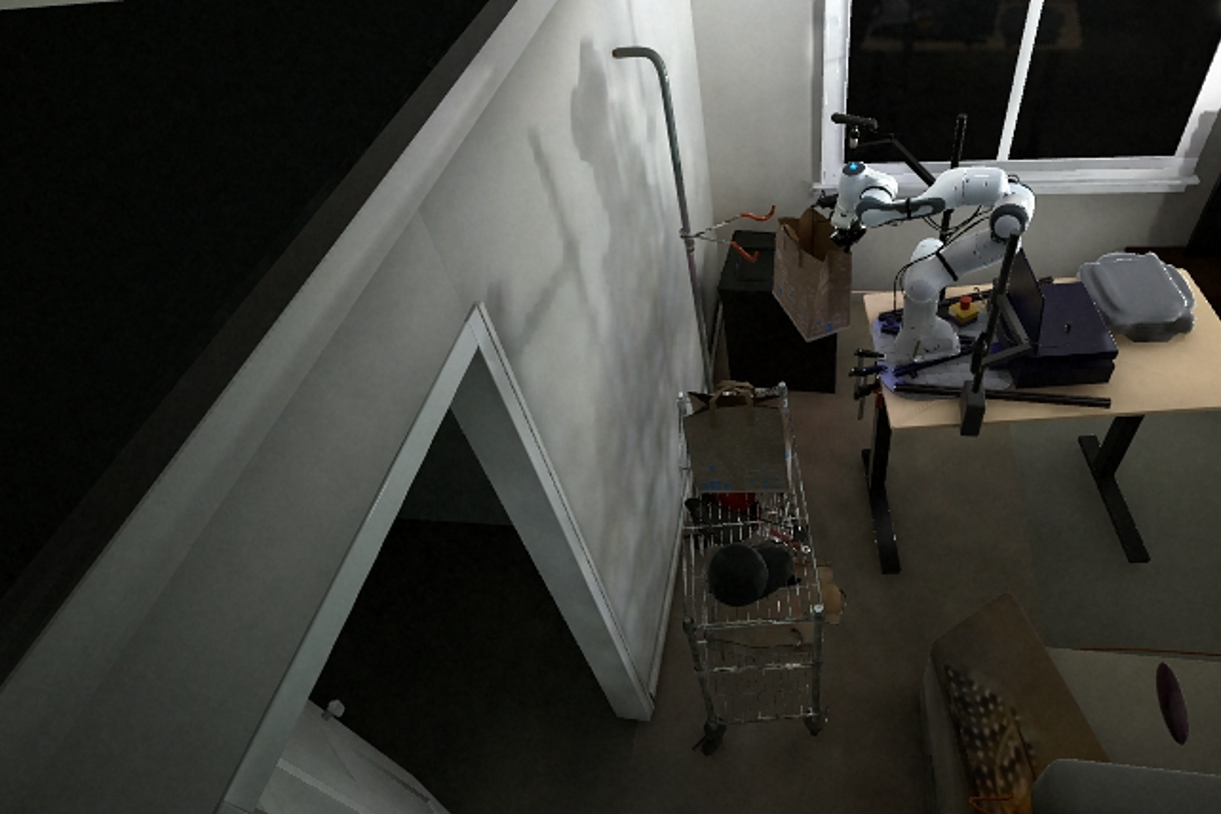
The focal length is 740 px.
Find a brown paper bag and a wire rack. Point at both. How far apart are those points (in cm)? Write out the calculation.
Brown paper bag: at (759, 463), depth ≈ 232.4 cm
Wire rack: at (712, 731), depth ≈ 273.1 cm
Offset in the image plane ≈ 102.6 cm
Depth offset = 273.1 - 232.4 = 40.7 cm
Distance = √(offset in the image plane² + depth offset²) = √(102.6² + 40.7²) = 110.4 cm
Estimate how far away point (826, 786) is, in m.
2.726
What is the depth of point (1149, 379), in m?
2.487
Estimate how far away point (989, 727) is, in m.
2.200
